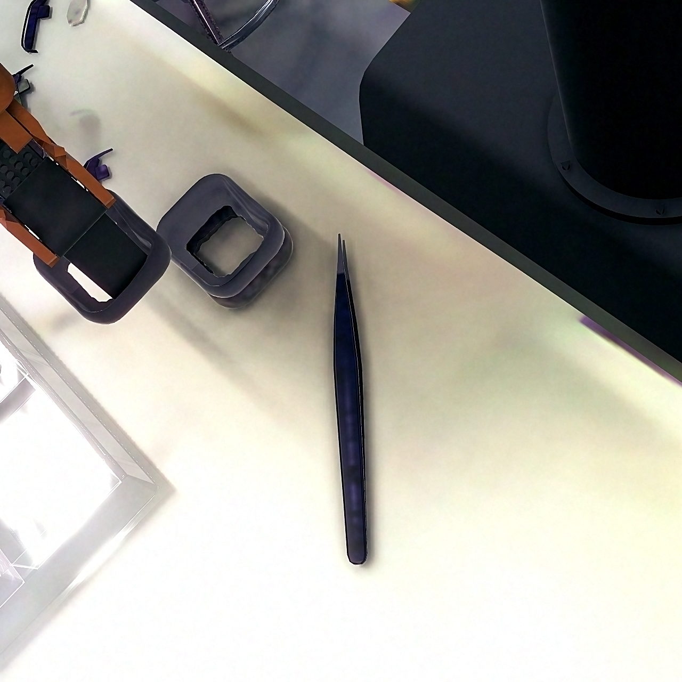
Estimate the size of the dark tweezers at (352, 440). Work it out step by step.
True size ≈ 14.4 cm
Opposite edges: (339, 233), (360, 564)
Apparent size = √((360 - 339)² + (564 - 233)²) = 332 px
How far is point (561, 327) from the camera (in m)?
0.42
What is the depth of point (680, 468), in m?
0.39
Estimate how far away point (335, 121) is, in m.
1.49
